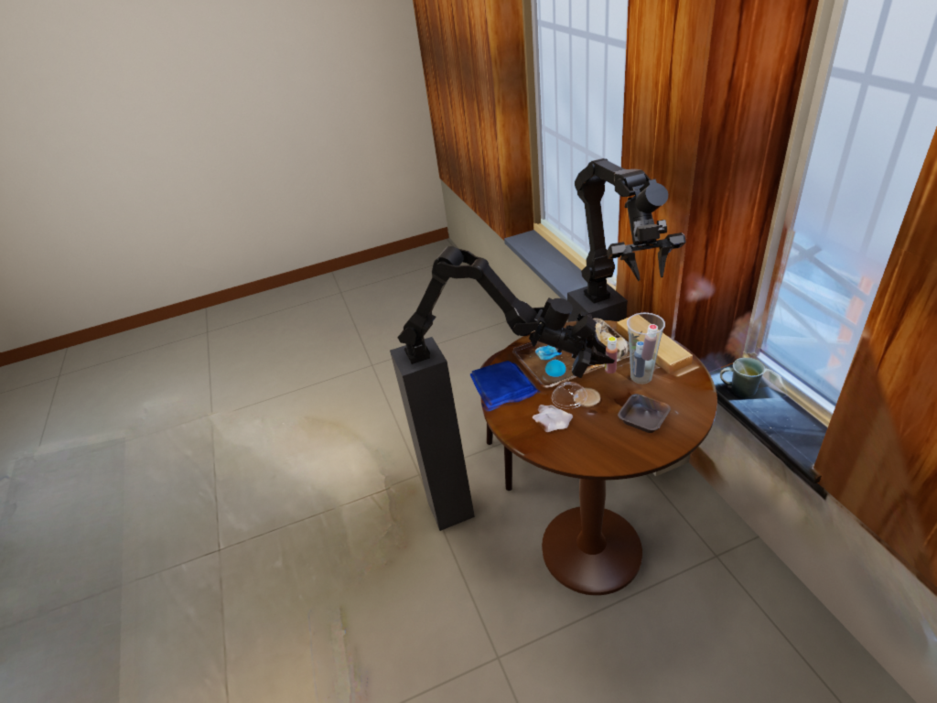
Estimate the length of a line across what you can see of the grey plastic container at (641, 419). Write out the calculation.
Actual size ≈ 10.5 cm
Opposite edges: (623, 405), (664, 420)
Apparent size = √((664 − 623)² + (420 − 405)²) = 44 px
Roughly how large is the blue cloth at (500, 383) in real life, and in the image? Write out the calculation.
Actual size ≈ 14.0 cm
Opposite edges: (477, 391), (526, 376)
Apparent size = √((526 − 477)² + (391 − 376)²) = 51 px
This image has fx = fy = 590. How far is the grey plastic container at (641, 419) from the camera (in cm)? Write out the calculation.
Depth = focal length × actual size ÷ apparent size = 590 × 10.5 ÷ 44 = 140.8 cm
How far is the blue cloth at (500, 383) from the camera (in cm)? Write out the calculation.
Depth = focal length × actual size ÷ apparent size = 590 × 14.0 ÷ 51 = 162.0 cm
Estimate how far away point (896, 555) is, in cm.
149.7
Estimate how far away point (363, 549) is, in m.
2.168
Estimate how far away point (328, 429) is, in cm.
268.9
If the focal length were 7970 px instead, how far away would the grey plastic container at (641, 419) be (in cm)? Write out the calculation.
Depth = focal length × actual size ÷ apparent size = 7970 × 10.5 ÷ 44 = 1901.9 cm
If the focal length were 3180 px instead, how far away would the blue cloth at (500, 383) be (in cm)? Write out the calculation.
Depth = focal length × actual size ÷ apparent size = 3180 × 14.0 ÷ 51 = 872.9 cm
